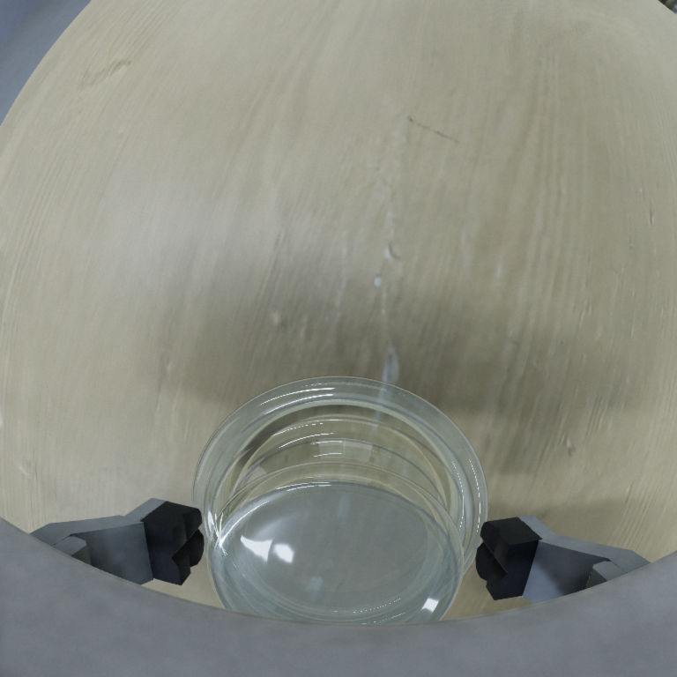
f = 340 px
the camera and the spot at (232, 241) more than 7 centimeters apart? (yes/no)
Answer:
yes
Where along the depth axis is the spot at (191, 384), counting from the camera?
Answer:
11.2 centimeters
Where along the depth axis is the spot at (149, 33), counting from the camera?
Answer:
12.3 centimeters
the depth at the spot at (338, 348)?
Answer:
11.1 centimeters
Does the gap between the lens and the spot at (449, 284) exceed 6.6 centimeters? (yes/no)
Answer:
yes
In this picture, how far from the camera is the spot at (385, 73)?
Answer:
11.5 centimeters
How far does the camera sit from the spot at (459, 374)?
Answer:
10.9 centimeters
